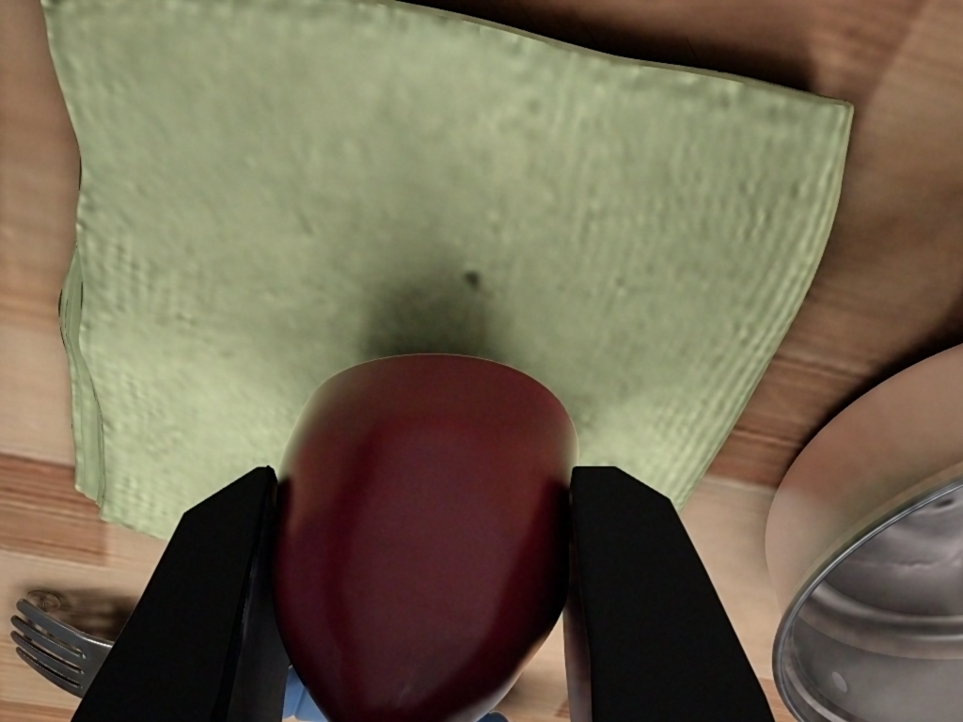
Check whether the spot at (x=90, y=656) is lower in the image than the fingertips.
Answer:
Yes.
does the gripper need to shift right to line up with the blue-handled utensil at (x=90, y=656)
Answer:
No.
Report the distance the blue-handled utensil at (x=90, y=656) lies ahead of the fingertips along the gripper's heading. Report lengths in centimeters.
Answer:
Roughly 1.7 cm.
